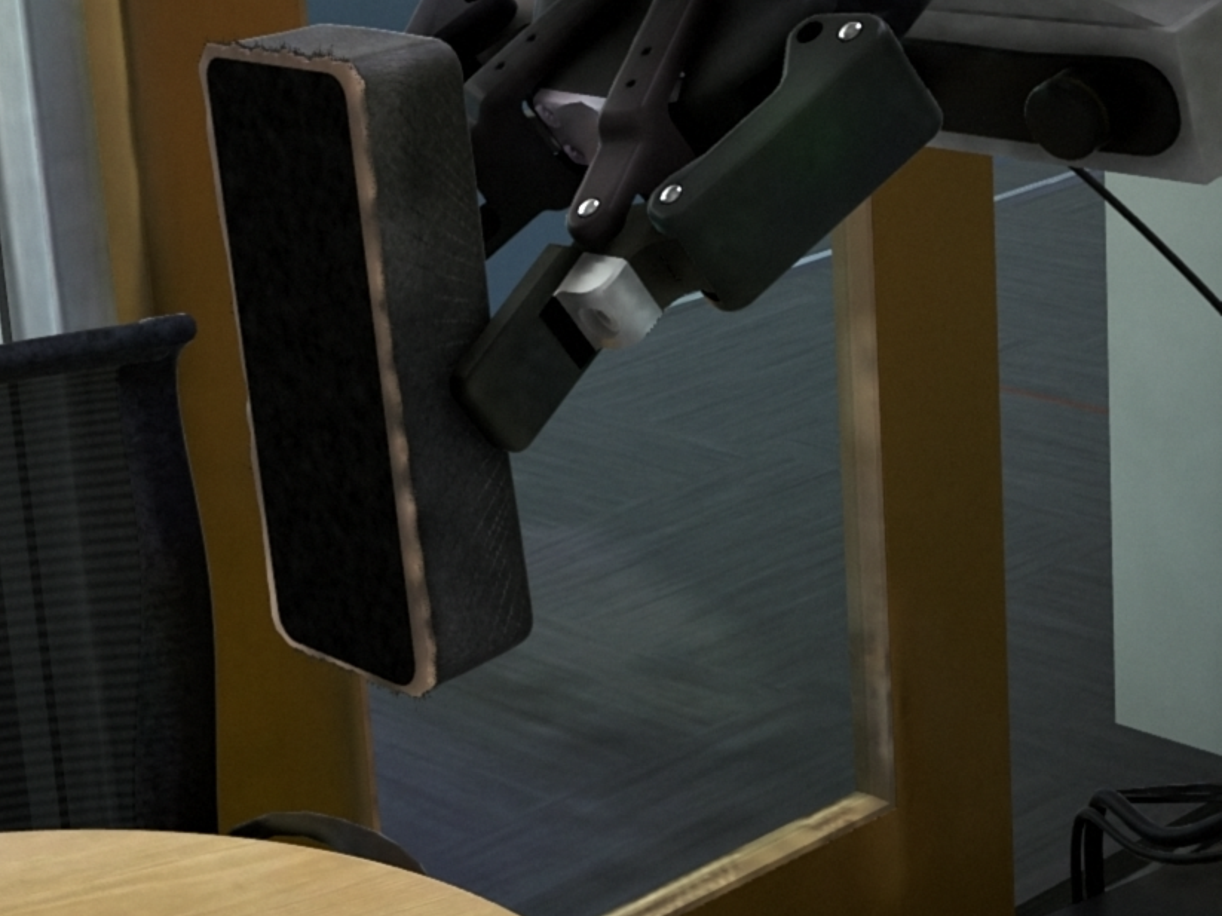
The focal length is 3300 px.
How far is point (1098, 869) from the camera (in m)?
1.546
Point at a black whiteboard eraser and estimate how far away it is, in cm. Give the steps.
Position in the image: (354, 202)
Edge pixels: (323, 23), (411, 696)
Apparent size = sqrt((411 - 323)^2 + (696 - 23)^2) = 679 px
Physical size ≈ 13.2 cm
Depth = focal length * physical size / apparent size = 3300 * 13.2 / 679 = 64.2 cm
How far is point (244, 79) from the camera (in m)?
0.633
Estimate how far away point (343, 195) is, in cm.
61.8
